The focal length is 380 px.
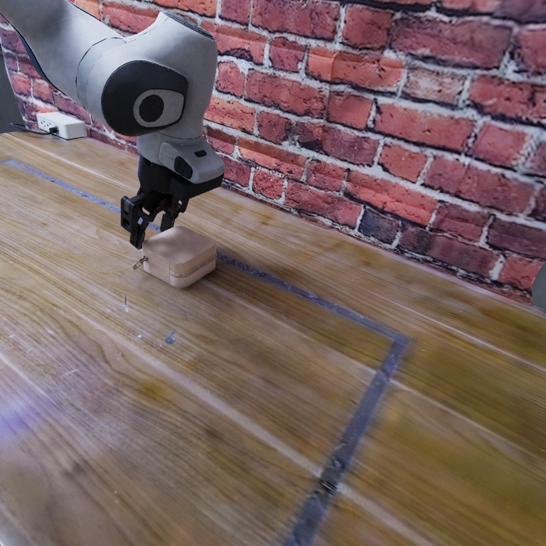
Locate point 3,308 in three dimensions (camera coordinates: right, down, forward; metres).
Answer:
(-0.383, 0.050, 0.547)

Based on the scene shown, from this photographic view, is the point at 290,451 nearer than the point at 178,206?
Yes

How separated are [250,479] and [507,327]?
50.7 cm

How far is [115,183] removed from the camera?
0.941 meters

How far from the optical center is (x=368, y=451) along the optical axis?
0.431m

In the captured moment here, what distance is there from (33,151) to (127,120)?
81.3 centimetres

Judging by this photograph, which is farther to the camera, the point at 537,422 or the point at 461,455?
the point at 537,422

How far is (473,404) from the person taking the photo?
1.652 feet

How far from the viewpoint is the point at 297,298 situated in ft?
2.125

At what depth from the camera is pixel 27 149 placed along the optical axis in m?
1.057

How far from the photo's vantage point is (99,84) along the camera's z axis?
40.5cm

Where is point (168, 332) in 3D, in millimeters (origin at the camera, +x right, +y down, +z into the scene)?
(-149, 84, 546)

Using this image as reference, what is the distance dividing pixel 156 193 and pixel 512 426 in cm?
58.7

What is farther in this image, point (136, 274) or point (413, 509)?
point (136, 274)

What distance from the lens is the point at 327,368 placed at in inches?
20.68

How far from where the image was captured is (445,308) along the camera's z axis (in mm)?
675

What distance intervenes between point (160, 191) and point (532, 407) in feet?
1.969

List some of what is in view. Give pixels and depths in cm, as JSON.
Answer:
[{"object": "pink jewelry box", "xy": [190, 248], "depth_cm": 63.8}, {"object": "white power strip", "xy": [67, 126], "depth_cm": 113.6}]
